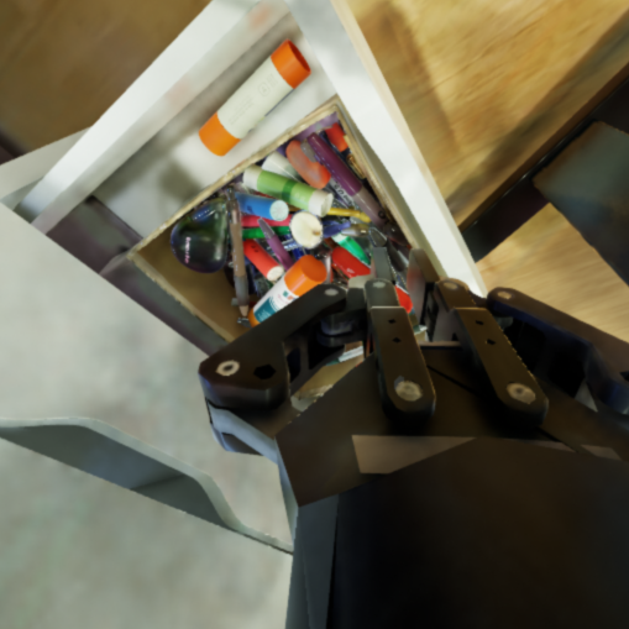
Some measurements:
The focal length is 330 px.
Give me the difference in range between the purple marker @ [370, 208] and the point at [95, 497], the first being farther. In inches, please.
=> 1.6 inches
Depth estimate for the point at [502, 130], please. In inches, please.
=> 21.3 inches
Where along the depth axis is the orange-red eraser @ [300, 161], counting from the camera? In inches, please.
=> 9.8 inches
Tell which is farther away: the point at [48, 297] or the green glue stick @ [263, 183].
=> the green glue stick @ [263, 183]
